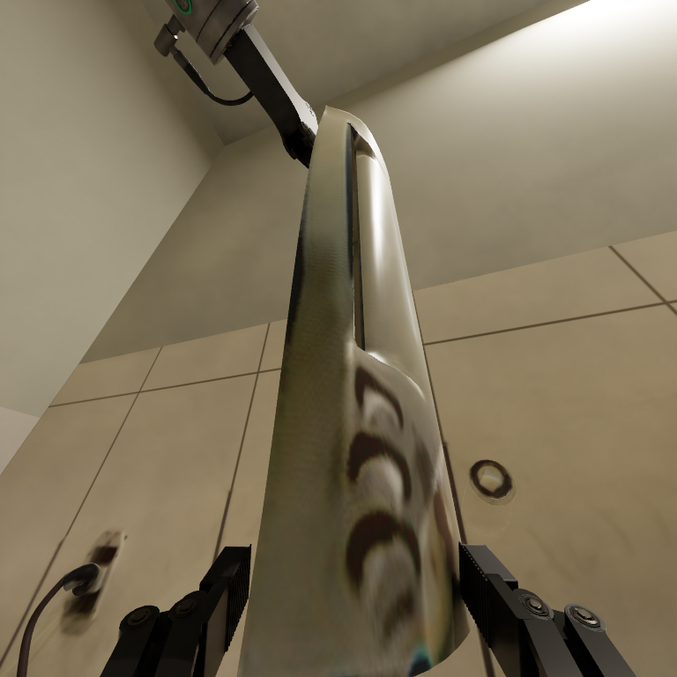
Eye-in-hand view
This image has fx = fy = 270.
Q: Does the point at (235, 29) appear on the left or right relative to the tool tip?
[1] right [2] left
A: [2] left
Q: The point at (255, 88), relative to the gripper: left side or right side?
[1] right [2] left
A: [2] left
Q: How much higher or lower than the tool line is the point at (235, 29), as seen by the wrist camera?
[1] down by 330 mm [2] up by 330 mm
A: [2] up by 330 mm
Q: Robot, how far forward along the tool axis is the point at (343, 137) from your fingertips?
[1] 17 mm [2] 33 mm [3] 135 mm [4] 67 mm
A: [4] 67 mm
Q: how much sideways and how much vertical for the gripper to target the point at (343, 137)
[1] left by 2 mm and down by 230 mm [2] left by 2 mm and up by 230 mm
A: [2] left by 2 mm and up by 230 mm
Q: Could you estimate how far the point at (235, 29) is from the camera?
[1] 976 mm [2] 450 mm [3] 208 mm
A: [3] 208 mm
